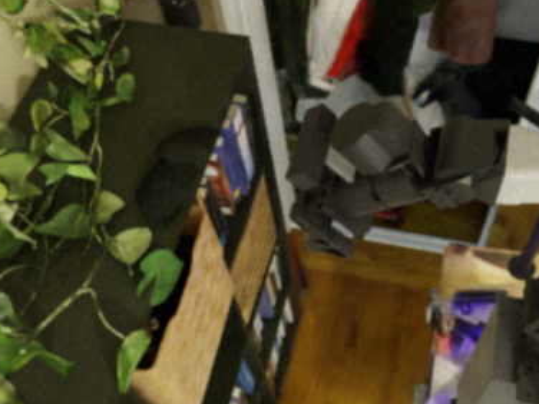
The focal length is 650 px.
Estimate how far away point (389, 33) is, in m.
1.90
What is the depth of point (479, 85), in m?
2.54
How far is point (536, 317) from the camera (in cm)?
85.3
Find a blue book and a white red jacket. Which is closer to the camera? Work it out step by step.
Blue book: at (230, 128), depth ~ 135.9 cm
White red jacket: at (351, 56), depth ~ 195.3 cm
Compare the depths: 135.9 < 195.3
Answer: blue book
